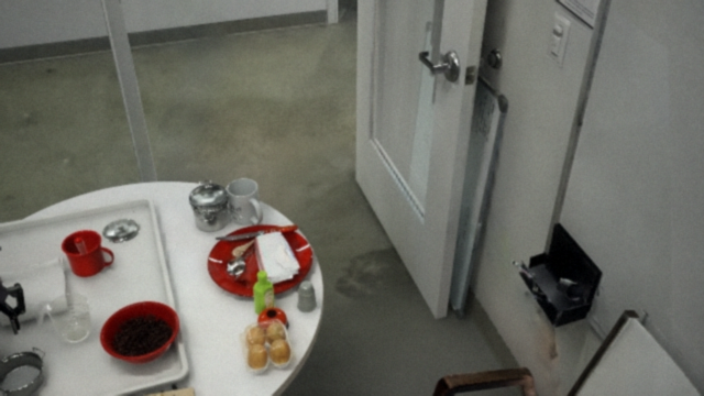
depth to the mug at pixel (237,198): 1.80 m
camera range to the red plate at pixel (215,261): 1.72 m
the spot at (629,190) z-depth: 1.56 m
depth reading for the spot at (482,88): 2.17 m
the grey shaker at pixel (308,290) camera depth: 1.58 m
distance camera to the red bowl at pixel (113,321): 1.52 m
